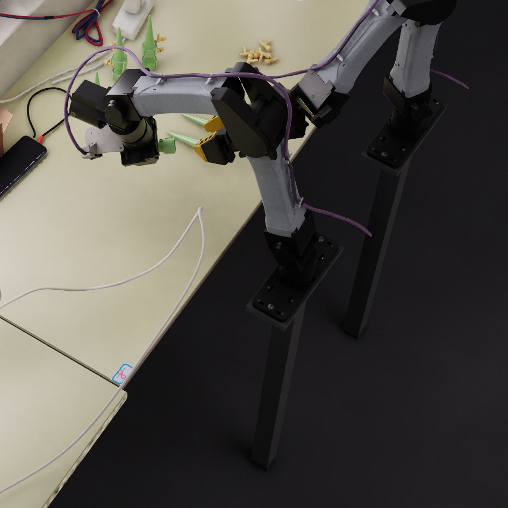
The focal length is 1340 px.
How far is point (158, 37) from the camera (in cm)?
265.5
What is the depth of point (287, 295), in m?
2.378
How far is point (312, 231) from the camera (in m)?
2.320
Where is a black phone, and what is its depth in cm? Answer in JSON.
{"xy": [1, 173], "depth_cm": 253.2}
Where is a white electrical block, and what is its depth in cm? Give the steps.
Position in the image: (121, 21)
Endpoints: (119, 9), (144, 22)
Span in the image = sqrt((144 - 119)^2 + (22 - 9)^2) = 28 px
True span: about 5.6 cm
Distance = focal length * true span / span in the image = 1340 * 5.6 / 28 = 268.0 cm
